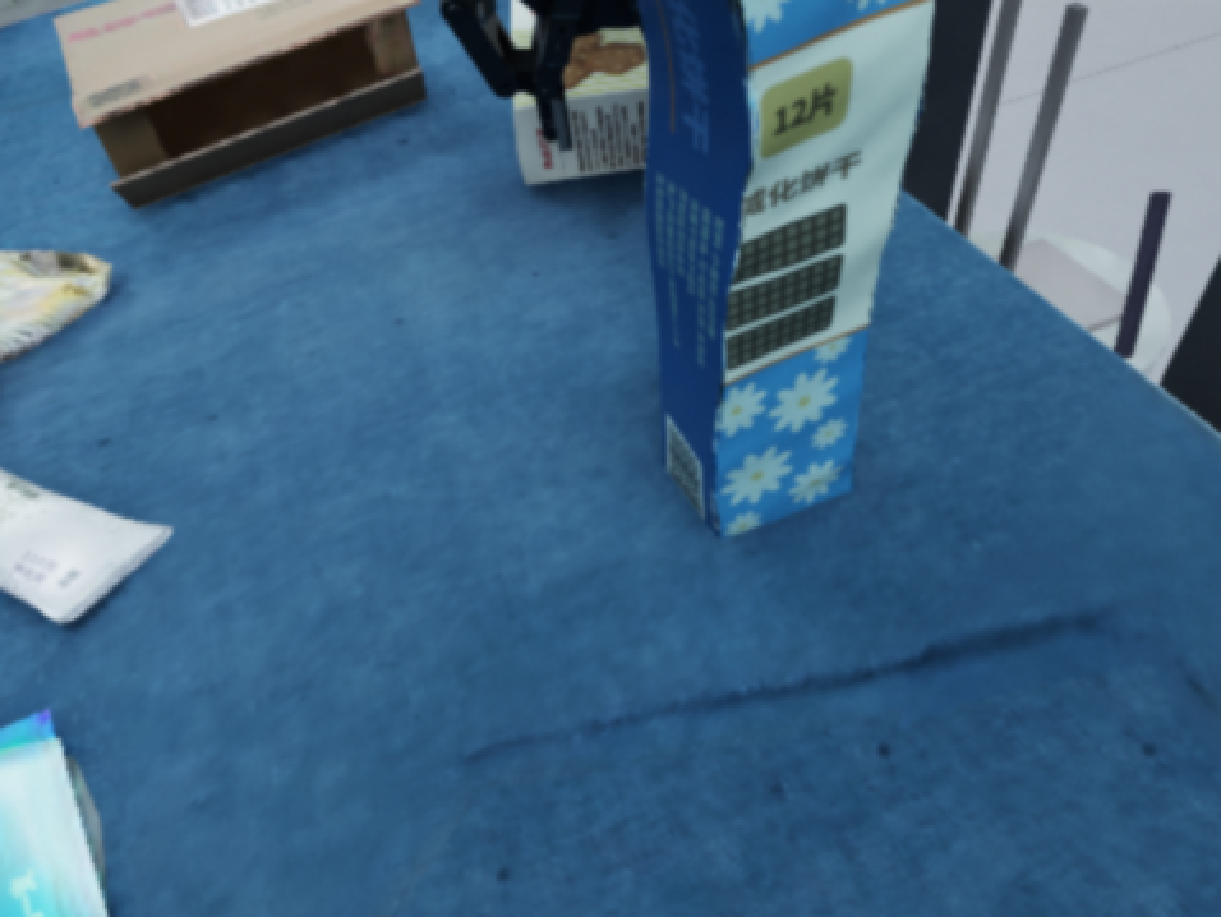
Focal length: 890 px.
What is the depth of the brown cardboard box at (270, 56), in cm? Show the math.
Real size ≈ 20.4 cm
Endpoints: (77, 119), (405, 13)
Apparent size = √((405 − 77)² + (119 − 13)²) = 345 px
Distance from the camera = focal length × real size ÷ apparent size = 890 × 20.4 ÷ 345 = 52.6 cm
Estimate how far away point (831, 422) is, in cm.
29.0
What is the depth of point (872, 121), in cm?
21.0
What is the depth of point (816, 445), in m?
0.296
